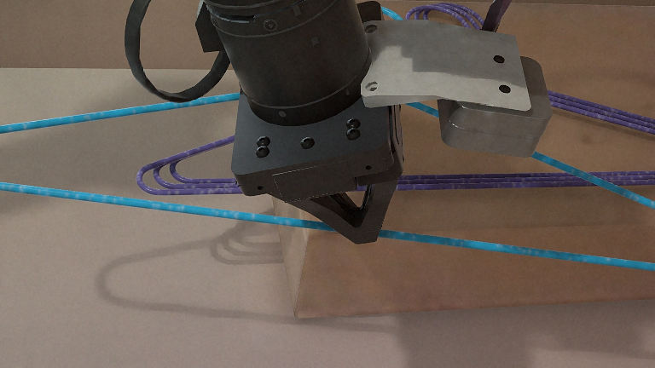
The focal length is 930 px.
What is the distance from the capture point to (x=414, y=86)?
375 mm

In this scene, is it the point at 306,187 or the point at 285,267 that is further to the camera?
the point at 285,267

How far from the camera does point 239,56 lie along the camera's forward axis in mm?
367

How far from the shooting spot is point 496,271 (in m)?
0.59

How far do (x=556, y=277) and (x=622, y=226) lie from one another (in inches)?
2.17

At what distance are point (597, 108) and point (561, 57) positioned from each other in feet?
0.23

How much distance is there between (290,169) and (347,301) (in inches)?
9.22

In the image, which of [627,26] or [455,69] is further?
[627,26]

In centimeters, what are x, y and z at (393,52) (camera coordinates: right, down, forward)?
(2.8, -5.6, 39.3)

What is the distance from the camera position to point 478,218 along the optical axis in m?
0.57

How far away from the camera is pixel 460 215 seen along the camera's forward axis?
567mm

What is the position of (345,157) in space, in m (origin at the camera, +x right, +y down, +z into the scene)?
(0.007, -0.011, 0.364)

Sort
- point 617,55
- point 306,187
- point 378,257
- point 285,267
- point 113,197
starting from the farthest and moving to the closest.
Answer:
point 617,55, point 285,267, point 378,257, point 113,197, point 306,187

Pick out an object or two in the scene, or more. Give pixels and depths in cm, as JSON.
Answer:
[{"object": "purple hanger", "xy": [185, 154], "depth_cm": 55.8}, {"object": "bright blue hanger", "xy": [123, 202], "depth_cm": 45.5}]

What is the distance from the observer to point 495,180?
585 millimetres

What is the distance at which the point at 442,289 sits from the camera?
1.953 ft

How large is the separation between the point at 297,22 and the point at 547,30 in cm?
43.5

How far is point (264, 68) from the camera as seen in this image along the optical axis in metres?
0.36
